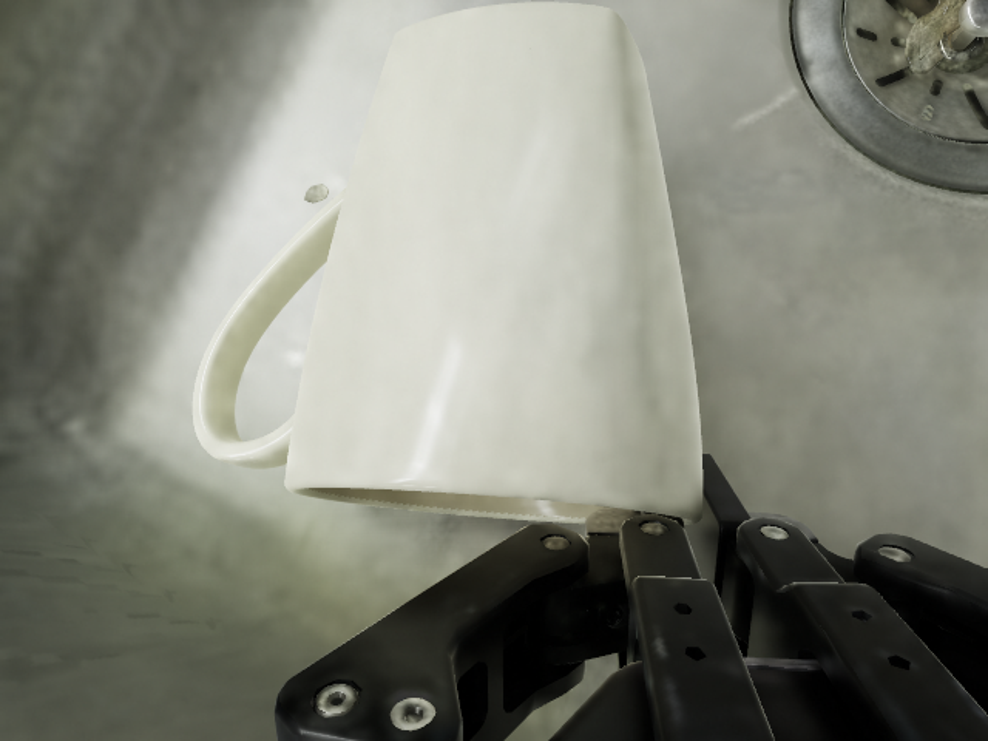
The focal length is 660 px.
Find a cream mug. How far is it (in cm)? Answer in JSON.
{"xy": [493, 223], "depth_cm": 12.2}
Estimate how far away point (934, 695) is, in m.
0.075
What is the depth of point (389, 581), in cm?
20.4
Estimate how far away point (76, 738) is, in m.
0.126
